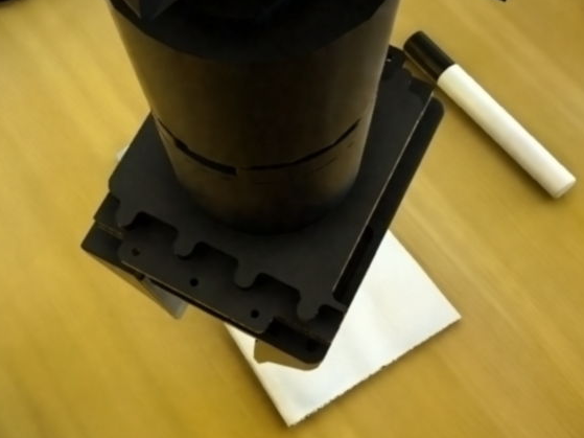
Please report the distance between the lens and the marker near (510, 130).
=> 47.8 centimetres.
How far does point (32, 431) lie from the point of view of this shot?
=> 38.1 centimetres.
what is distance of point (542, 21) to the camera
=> 55.1 centimetres.
